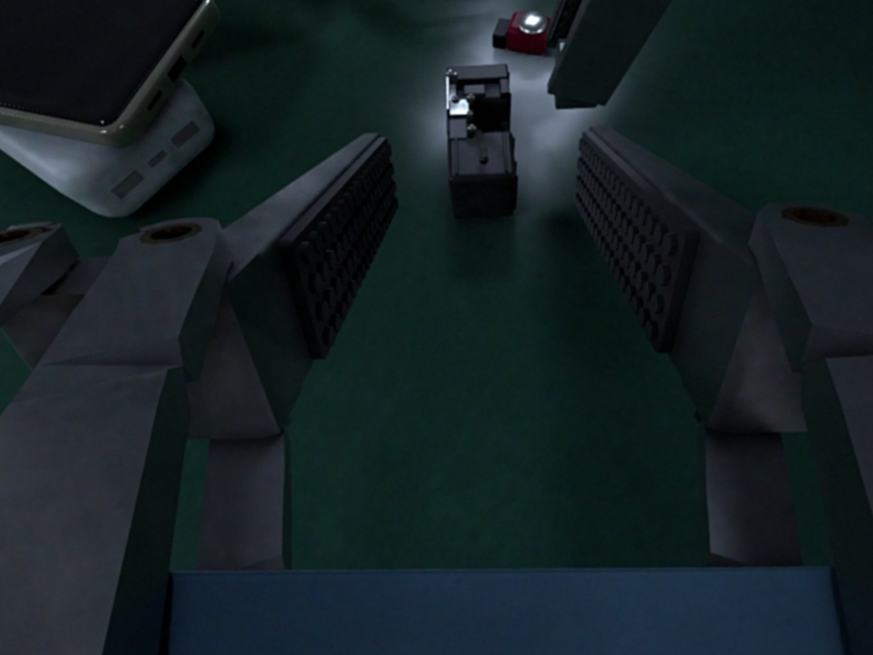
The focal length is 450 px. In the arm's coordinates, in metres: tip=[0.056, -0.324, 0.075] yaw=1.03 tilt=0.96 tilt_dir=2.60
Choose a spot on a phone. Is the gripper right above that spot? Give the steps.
Phone: pixel (128, 59)
Spot straight below the gripper: (488, 273)
Offset right in the picture ≈ -0.139 m
Offset up in the picture ≈ 0.078 m
Picture right, in the arm's axes = (cos(yaw), sin(yaw)) = (cos(1.03), sin(1.03)) = (0.515, 0.857)
Picture up, in the arm's axes = (-sin(yaw), cos(yaw)) = (-0.857, 0.515)
Move = offset right * picture right + offset up * picture up = -0.139 * (0.515, 0.857) + 0.078 * (-0.857, 0.515) = (-0.138, -0.079) m
Goal = tip + move = (0.056, -0.324) + (-0.138, -0.079) = (-0.082, -0.403) m
Distance to move = sqrt((-0.138)^2 + (-0.079)^2) = 0.159 m
Lined up (within 0.02 m)? 0.159 >= 0.02, so no
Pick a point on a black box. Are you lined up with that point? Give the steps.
Black box: pixel (485, 172)
Spot straight below the gripper: (488, 273)
Offset right in the picture ≈ 0.001 m
Offset up in the picture ≈ 0.028 m
Picture right, in the arm's axes = (cos(yaw), sin(yaw)) = (cos(1.03), sin(1.03)) = (0.515, 0.857)
Picture up, in the arm's axes = (-sin(yaw), cos(yaw)) = (-0.857, 0.515)
Move = offset right * picture right + offset up * picture up = 0.001 * (0.515, 0.857) + 0.028 * (-0.857, 0.515) = (-0.023, 0.015) m
Goal = tip + move = (0.056, -0.324) + (-0.023, 0.015) = (0.033, -0.309) m
Distance to move = sqrt((-0.023)^2 + 0.015^2) = 0.027 m
Lined up (within 0.02 m)? 0.027 >= 0.02, so no
